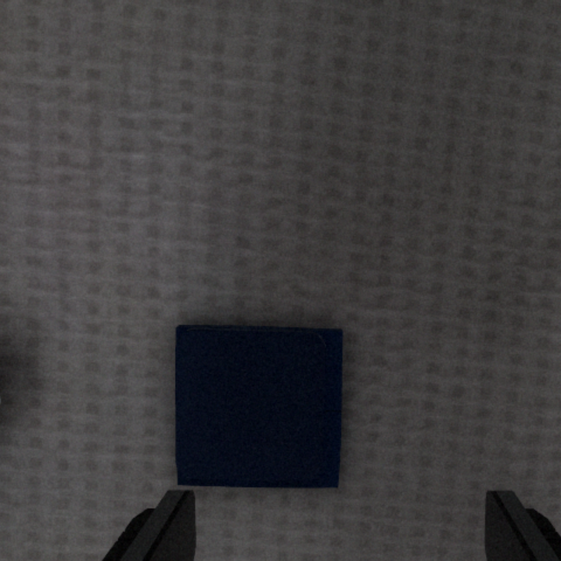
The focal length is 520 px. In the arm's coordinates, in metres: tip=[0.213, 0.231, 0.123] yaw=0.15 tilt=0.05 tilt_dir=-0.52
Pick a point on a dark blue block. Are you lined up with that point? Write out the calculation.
Dark blue block: pixel (247, 410)
Going straight down, the gripper lands at: (335, 438)
Error right in the image ≈ -0.034 m
Error up in the image ≈ 0.014 m
Image right, in the arm's axes = (cos(yaw), sin(yaw)) = (cos(0.15), sin(0.15)) = (0.989, 0.149)
Image up, in the arm's axes = (-sin(yaw), cos(yaw)) = (-0.149, 0.989)
Move = error right · image right + error up · image up = -0.034 · (0.989, 0.149) + 0.014 · (-0.149, 0.989) = (-0.036, 0.009) m
Goal = tip + move = (0.213, 0.231) + (-0.036, 0.009) = (0.177, 0.240) m
Length of the move = √((-0.036)² + 0.009²) = 0.037 m
Lined up (within 0.02 m)? 0.037 ≥ 0.02, so no
